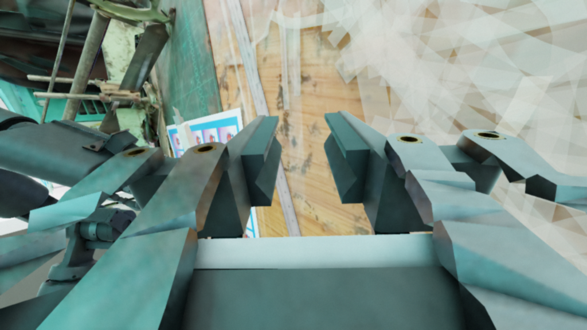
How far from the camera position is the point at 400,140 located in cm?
4.8

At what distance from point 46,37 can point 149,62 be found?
10.06 inches

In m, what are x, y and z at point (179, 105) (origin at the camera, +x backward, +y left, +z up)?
(-0.542, 0.337, 0.175)

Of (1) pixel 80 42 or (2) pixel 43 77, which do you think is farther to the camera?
(1) pixel 80 42

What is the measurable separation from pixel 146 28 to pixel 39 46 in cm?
32.2

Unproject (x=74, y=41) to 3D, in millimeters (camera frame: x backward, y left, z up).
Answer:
(-516, 614, 346)

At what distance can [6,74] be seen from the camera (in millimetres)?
494

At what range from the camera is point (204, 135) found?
0.464 m

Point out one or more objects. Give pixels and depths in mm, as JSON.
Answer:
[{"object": "loose plastic strip", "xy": [525, 87], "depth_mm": 108}, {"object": "long steel ruler", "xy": [237, 19], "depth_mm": 295}]

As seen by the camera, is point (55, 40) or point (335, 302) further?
point (55, 40)

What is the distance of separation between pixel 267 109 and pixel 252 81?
57 millimetres

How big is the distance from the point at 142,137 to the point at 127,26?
1.055 feet

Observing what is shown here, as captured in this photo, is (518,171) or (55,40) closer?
(518,171)

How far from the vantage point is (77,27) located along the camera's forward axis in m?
0.514

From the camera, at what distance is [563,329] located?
0.045ft

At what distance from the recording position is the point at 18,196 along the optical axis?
0.300 meters

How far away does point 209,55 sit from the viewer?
37.2cm

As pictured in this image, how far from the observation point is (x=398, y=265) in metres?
0.025
